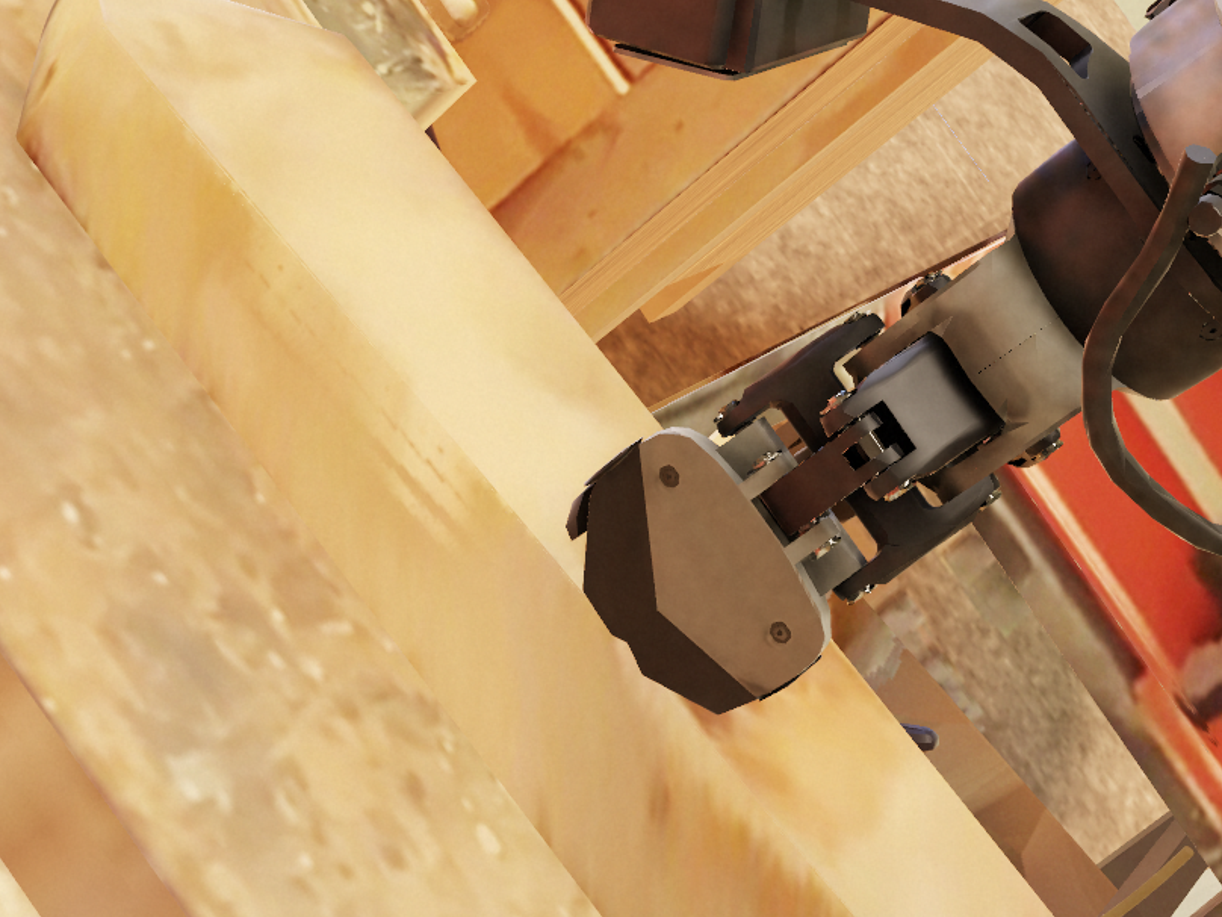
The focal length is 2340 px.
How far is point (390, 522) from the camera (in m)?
0.564
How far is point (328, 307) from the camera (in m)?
0.556
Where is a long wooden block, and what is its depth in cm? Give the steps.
Position in the image: (381, 301)
Endpoints: (385, 629), (652, 416)
Apparent span = √((652 - 385)² + (629 - 416)²) = 342 px
True span ≈ 8.5 cm
Depth = focal length · true span / apparent span = 2340 · 8.5 / 342 = 58.2 cm
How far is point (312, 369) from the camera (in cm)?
56.1
